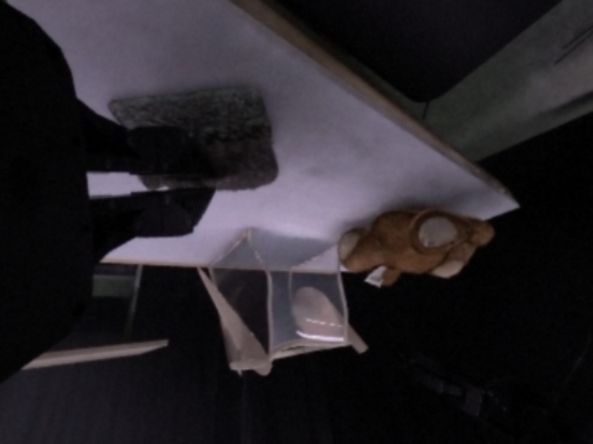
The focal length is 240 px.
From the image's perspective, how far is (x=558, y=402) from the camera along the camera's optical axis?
1.430 feet

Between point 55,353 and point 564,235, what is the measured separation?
2.108m

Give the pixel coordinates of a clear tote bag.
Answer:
[303, 293]

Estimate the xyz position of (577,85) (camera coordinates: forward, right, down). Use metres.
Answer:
(1.052, 1.271, -0.631)

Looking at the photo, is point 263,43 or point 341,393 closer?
point 263,43

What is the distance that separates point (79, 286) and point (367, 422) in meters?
1.741

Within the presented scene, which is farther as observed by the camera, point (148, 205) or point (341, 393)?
point (341, 393)

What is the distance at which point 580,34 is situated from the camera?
82.6 cm

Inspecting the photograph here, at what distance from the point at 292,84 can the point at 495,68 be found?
1.167m

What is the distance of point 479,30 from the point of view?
0.459 metres

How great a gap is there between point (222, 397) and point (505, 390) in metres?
1.322

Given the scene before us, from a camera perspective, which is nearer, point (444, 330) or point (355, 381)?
point (444, 330)

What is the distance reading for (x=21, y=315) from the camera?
0.183 ft

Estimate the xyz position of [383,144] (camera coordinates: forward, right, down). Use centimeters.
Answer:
(29.1, 10.7, -9.9)

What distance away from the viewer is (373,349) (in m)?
1.446

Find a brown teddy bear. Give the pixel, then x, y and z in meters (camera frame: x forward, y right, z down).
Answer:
(397, 242), at (0.439, 0.178, 0.030)

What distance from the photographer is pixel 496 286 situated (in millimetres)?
1072

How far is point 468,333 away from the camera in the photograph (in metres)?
1.141

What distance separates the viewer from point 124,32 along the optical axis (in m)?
0.149
